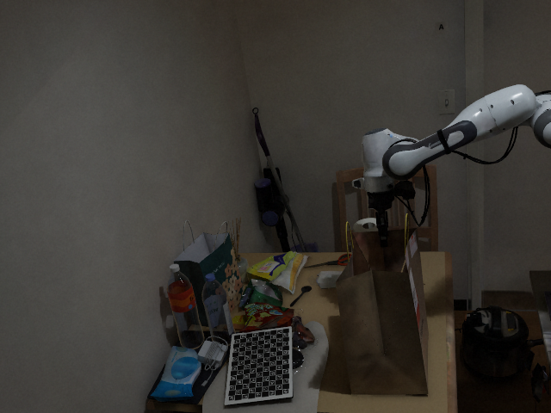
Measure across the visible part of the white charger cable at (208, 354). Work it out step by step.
Physical size: about 8.3 cm
Opposite edges: (199, 350), (222, 360)
Apparent size = sqrt((222 - 199)^2 + (360 - 350)^2) = 25 px
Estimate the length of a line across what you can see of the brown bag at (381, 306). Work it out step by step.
Physical size: about 47.6 cm
Opposite edges: (374, 231), (391, 394)
Apparent size = sqrt((391 - 374)^2 + (394 - 231)^2) = 164 px
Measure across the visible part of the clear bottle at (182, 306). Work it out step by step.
Physical size: about 8.0 cm
Opposite edges: (171, 309), (196, 303)
Apparent size = sqrt((196 - 171)^2 + (309 - 303)^2) = 26 px
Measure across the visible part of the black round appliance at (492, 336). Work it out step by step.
Physical size: about 33.6 cm
Opposite edges: (485, 308), (504, 381)
Apparent size = sqrt((504 - 485)^2 + (381 - 308)^2) = 75 px
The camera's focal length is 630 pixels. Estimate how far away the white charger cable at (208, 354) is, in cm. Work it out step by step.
Depth = focal length * physical size / apparent size = 630 * 8.3 / 25 = 209.2 cm
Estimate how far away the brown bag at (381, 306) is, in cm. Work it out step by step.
Depth = focal length * physical size / apparent size = 630 * 47.6 / 164 = 182.9 cm
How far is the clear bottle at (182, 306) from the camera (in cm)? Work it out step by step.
Depth = focal length * physical size / apparent size = 630 * 8.0 / 26 = 193.8 cm
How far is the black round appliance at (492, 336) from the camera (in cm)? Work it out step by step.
Depth = focal length * physical size / apparent size = 630 * 33.6 / 75 = 282.2 cm
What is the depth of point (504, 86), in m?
2.799
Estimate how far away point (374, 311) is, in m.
1.747
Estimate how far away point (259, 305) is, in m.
2.229
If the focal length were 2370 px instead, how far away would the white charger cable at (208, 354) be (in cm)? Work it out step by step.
Depth = focal length * physical size / apparent size = 2370 * 8.3 / 25 = 786.8 cm
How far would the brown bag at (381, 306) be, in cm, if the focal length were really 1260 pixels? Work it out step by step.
Depth = focal length * physical size / apparent size = 1260 * 47.6 / 164 = 365.7 cm
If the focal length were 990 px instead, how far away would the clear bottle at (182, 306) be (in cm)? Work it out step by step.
Depth = focal length * physical size / apparent size = 990 * 8.0 / 26 = 304.6 cm
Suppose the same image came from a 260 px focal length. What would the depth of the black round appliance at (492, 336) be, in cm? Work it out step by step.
Depth = focal length * physical size / apparent size = 260 * 33.6 / 75 = 116.5 cm
